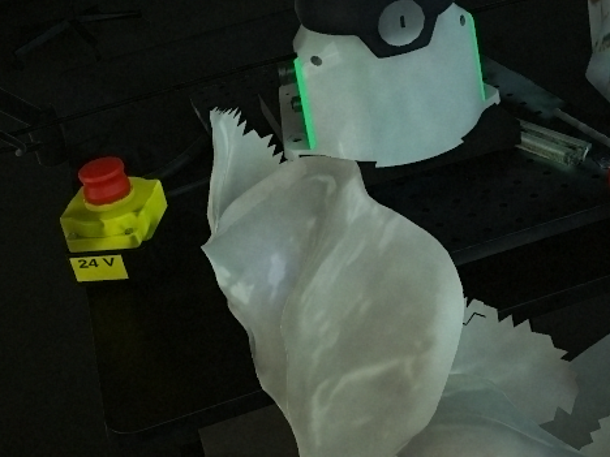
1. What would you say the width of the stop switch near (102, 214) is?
Somewhere near 9.8 cm.
